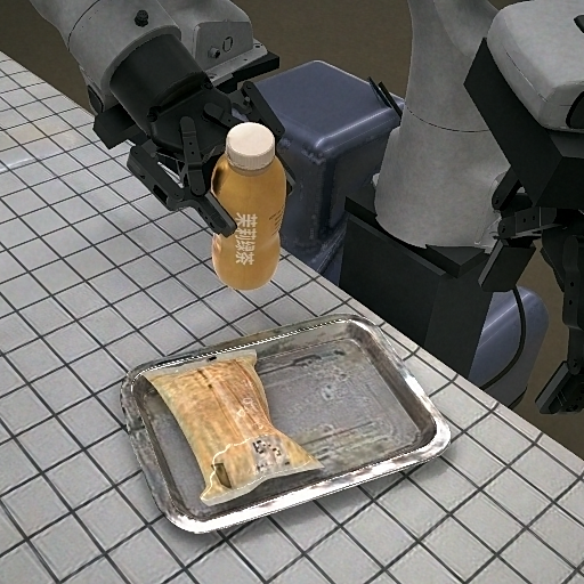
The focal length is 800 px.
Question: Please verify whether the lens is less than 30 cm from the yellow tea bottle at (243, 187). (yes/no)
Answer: No.

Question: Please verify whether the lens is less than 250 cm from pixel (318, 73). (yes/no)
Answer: Yes.

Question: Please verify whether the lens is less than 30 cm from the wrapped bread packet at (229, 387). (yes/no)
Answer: No.

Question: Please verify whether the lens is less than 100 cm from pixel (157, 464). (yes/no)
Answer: Yes.

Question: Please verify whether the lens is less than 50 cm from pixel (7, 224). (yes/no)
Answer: No.

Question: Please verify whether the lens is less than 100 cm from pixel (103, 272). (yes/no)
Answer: Yes.

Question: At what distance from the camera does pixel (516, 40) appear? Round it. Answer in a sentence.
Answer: It's 32 cm away.

